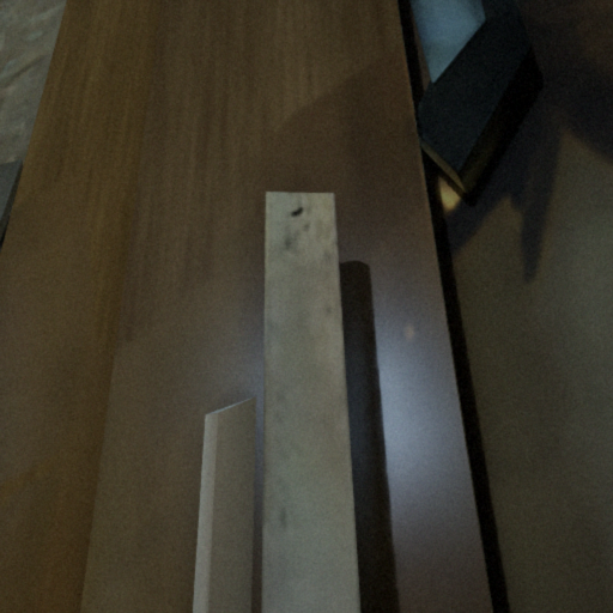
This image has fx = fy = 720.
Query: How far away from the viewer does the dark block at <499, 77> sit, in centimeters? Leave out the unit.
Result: 25.3
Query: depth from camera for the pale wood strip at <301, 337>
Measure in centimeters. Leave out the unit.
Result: 18.6
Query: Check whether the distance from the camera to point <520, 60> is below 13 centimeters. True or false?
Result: false
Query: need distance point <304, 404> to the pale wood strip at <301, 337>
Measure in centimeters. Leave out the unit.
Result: 1.9
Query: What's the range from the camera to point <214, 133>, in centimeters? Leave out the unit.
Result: 27.6
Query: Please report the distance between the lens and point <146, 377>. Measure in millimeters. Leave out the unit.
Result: 226
